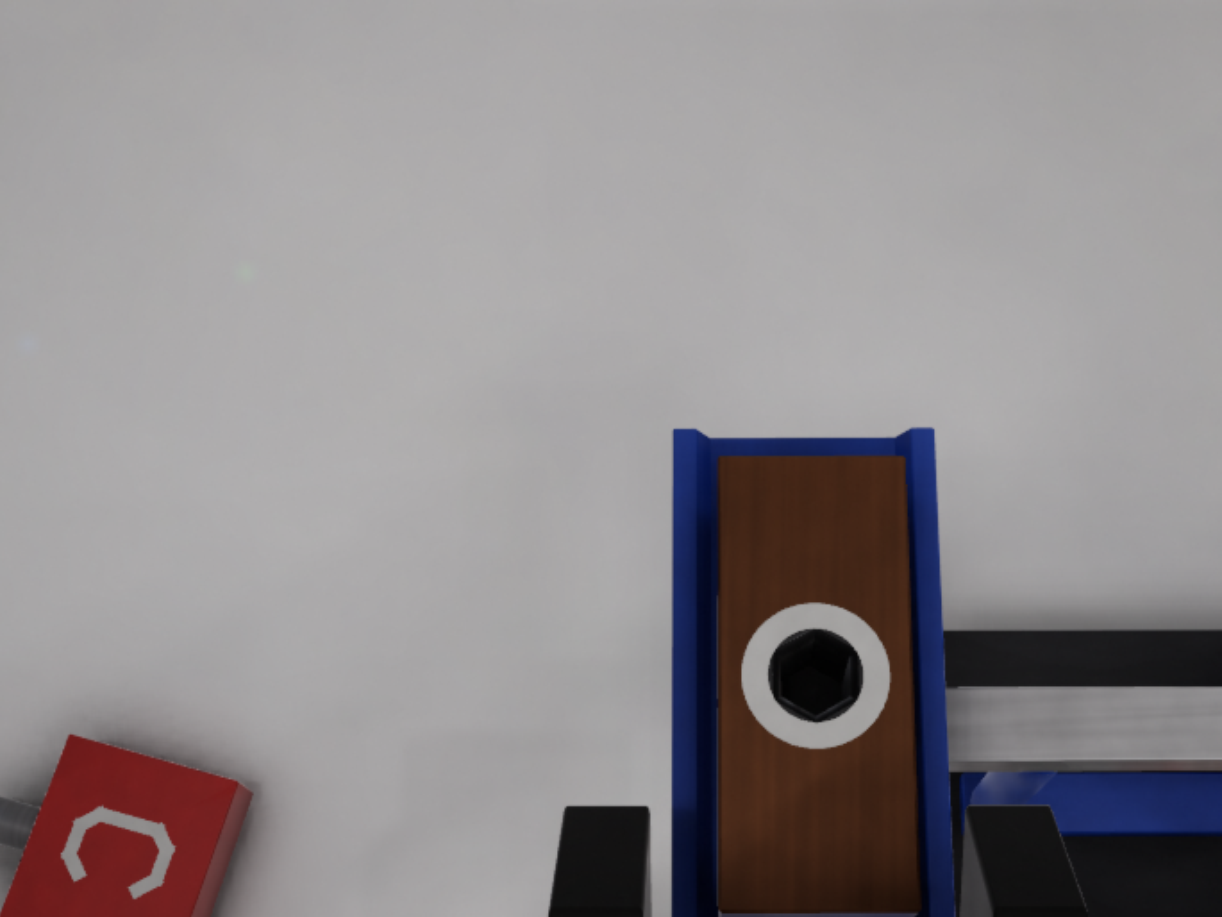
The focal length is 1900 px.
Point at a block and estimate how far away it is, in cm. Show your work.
Location: (838, 558)
Edges: (718, 694), (914, 693)
Size in the image = √((914 − 718)² + (694 − 693)²) = 196 px
Real size ≈ 1.8 cm
Distance = focal length × real size / size in the image = 1900 × 1.8 / 196 = 17.4 cm
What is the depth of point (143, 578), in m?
0.268
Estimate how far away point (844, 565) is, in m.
0.182
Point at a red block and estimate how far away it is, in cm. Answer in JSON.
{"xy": [168, 835], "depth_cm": 24.7}
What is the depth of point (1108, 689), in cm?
20.0
